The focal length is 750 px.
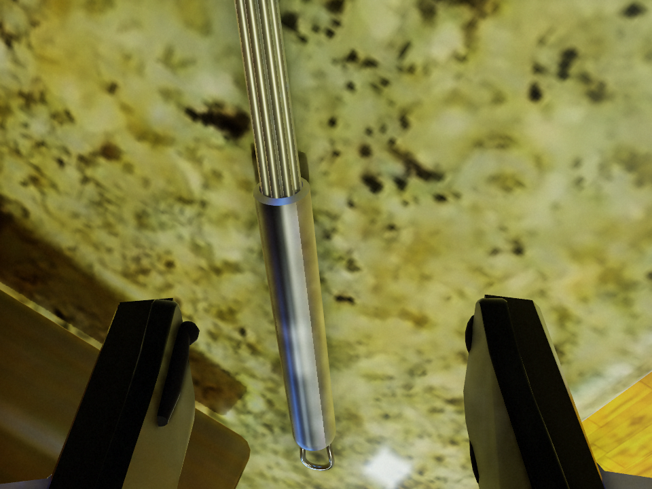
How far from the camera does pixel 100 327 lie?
1.019ft

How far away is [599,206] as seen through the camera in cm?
21.6

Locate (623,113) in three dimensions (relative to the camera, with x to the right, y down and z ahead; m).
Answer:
(0.080, -0.035, 0.198)

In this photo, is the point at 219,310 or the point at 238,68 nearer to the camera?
the point at 238,68

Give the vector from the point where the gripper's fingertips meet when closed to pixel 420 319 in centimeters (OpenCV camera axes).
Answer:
(3.2, 1.2, 16.0)

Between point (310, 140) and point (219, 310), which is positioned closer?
point (310, 140)

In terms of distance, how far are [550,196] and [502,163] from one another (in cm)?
1.7

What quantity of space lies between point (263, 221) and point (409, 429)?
11.6cm

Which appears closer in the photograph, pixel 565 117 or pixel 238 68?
pixel 565 117

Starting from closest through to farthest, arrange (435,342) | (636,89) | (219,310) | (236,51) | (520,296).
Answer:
(636,89) < (236,51) < (520,296) < (435,342) < (219,310)

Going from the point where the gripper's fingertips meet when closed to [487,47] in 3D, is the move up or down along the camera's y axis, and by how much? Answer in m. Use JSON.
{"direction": "up", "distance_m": 0.066}

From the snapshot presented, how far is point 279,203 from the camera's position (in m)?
0.22

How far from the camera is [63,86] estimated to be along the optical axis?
24.6 cm

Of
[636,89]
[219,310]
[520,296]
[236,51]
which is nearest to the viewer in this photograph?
[636,89]

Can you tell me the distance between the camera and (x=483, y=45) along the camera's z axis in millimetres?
199

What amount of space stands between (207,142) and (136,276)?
0.237 ft

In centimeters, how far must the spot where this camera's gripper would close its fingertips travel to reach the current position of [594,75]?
13.1

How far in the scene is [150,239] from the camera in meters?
0.27

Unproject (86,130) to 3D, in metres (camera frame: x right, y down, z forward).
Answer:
(-0.081, -0.038, 0.253)

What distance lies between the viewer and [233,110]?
9.15 inches

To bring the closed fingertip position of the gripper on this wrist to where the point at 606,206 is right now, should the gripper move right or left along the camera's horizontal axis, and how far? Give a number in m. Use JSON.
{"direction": "right", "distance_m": 0.080}

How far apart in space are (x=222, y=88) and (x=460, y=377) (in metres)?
0.13

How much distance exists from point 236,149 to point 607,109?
0.368 ft

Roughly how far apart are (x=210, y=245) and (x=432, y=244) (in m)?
0.08

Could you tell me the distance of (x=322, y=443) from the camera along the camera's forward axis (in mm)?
288

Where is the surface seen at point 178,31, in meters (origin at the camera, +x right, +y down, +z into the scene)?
(-0.044, -0.063, 0.222)

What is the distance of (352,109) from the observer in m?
0.22
